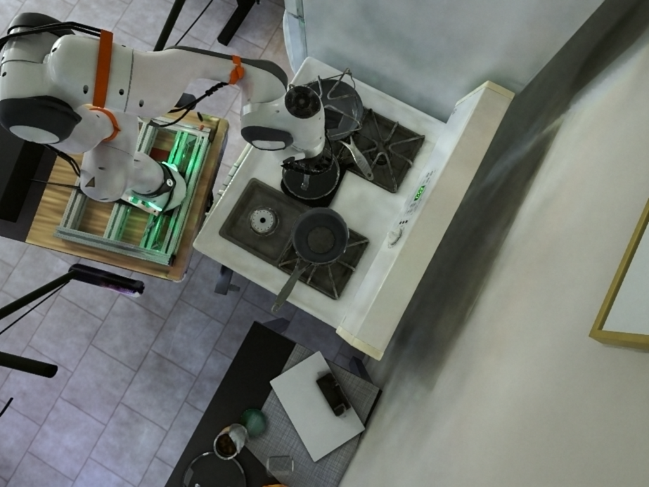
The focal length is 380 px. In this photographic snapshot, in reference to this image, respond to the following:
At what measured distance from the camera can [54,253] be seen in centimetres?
213.9

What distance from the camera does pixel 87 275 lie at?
4.256ft

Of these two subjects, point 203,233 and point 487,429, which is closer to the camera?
point 487,429

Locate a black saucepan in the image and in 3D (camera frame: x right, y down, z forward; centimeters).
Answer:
(302, 227), at (-7.0, -5.0, 117.3)

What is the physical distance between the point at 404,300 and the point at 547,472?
49.1 cm

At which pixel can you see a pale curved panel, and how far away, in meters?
[291,35], 1.297 meters

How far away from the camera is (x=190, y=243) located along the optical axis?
1.32 m

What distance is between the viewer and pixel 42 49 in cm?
62.1

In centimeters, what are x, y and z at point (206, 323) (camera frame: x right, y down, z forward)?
(-64.3, 43.8, 206.4)

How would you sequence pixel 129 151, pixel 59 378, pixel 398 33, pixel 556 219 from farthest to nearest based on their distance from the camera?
pixel 59 378
pixel 398 33
pixel 129 151
pixel 556 219

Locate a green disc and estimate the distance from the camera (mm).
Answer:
[253, 426], 1274 mm

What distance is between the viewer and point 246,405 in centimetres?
128.9

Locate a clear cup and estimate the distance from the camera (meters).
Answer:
(275, 468), 1.253 meters

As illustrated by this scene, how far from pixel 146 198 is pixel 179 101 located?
0.42 meters

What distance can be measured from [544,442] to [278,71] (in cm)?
77.6

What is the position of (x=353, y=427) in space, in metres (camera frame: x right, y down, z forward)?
(0.099, 0.617, 1.265)

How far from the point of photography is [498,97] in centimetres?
97.8

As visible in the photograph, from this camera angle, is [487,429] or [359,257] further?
[359,257]

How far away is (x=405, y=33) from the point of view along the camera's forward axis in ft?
3.37

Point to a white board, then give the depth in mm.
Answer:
(318, 389), 1286 mm

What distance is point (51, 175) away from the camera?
1.37 m

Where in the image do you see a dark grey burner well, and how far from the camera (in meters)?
(236, 221), 1.242 meters

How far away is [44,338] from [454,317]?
2180mm
